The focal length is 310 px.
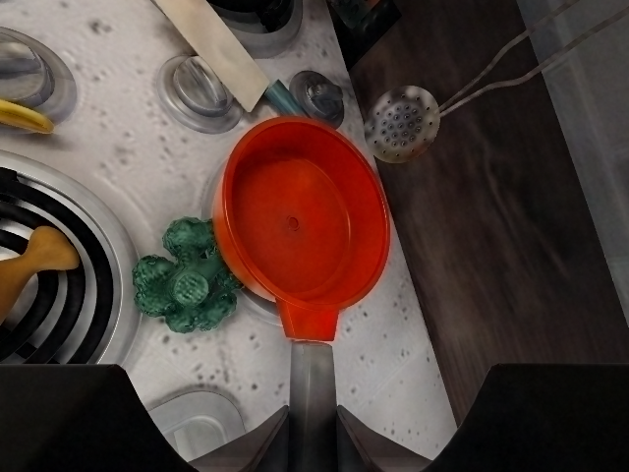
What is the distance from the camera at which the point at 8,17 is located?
15.5 cm

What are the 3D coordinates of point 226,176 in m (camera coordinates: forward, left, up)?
(0.117, 0.033, 0.022)

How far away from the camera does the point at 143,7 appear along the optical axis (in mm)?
195

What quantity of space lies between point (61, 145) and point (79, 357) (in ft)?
0.34

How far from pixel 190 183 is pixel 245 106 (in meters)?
0.07

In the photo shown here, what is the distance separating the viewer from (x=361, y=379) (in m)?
0.23

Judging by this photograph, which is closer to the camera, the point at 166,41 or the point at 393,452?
the point at 393,452

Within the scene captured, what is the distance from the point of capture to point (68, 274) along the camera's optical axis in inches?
5.20

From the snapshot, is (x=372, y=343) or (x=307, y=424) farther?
(x=372, y=343)

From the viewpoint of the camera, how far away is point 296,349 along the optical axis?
4.55 inches

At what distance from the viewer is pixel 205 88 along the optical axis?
190 millimetres

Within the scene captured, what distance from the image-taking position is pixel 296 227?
0.16 metres

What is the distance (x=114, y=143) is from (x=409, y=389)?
268 millimetres

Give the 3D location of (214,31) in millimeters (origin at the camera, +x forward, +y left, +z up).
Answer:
(202, 65, 133)

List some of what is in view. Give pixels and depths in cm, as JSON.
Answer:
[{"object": "skimmer", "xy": [434, 111], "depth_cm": 17.6}, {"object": "green broccoli", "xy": [165, 281], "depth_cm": 14.2}, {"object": "drumstick", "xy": [57, 257], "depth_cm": 12.2}, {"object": "cream kitchen utensil", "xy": [191, 19], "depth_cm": 19.3}, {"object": "stove knob", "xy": [206, 103], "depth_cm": 19.2}, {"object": "orange pot", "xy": [334, 249], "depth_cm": 17.3}]

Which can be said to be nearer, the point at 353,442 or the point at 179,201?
the point at 353,442

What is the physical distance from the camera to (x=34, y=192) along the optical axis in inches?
5.19

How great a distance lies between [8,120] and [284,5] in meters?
0.20
